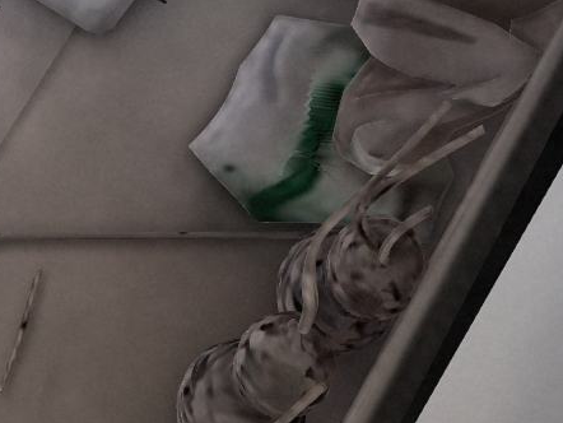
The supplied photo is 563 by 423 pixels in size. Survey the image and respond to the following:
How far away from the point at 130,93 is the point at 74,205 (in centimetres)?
7.8

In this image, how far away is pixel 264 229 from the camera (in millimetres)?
852

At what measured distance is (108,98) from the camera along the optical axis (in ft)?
2.855

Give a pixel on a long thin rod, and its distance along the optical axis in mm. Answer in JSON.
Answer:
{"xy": [94, 235], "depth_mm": 837}

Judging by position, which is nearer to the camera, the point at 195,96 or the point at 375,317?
the point at 375,317

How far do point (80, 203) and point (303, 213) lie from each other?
12.9 cm

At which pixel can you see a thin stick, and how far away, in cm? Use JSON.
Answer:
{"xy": [38, 275], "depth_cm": 82.7}

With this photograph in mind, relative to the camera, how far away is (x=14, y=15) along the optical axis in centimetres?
87.9

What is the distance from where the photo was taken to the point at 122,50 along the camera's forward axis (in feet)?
2.892

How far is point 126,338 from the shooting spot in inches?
32.41

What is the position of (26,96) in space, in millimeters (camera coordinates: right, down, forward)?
(-151, -68, 863)

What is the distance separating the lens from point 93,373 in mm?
815

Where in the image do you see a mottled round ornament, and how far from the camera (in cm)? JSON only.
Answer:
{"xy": [315, 393], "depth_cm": 61.9}

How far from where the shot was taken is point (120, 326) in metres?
0.825

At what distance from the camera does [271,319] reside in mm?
742

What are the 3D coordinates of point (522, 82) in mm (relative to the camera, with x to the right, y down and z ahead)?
(127, -68, 774)

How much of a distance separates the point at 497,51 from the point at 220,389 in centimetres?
23.2

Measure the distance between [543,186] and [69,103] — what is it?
0.922 m

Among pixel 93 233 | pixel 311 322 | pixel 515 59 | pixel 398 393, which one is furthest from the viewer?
pixel 93 233

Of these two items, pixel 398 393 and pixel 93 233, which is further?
pixel 93 233
